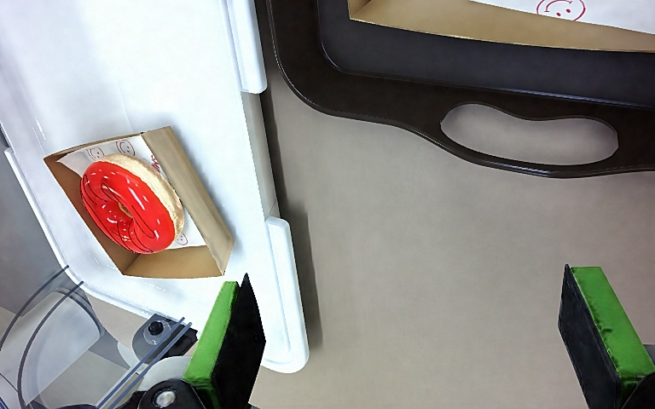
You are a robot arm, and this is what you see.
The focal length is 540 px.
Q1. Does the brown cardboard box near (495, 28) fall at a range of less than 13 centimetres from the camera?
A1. no

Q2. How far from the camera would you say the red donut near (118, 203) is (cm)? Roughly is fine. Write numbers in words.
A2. forty-seven centimetres

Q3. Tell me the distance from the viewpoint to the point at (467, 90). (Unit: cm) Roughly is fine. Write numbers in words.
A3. twenty-eight centimetres

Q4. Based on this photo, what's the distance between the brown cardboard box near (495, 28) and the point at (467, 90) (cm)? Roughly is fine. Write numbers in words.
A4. five centimetres

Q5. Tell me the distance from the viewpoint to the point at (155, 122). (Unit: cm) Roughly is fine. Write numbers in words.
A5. forty-two centimetres

